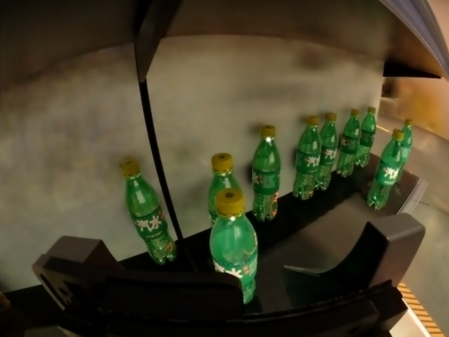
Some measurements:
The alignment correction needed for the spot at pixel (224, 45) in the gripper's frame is 0.9 centimetres to the left and 22.2 centimetres up.
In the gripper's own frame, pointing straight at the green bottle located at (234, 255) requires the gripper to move down.
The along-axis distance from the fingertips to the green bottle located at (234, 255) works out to 6.5 centimetres.
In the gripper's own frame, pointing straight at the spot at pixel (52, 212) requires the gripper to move down.
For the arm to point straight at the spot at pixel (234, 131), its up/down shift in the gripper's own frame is 6.0 centimetres up.
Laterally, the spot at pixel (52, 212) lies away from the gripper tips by 33.6 centimetres to the left.
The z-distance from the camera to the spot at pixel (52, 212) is 25.5 centimetres.
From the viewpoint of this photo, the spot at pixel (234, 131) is 39.7 centimetres away.
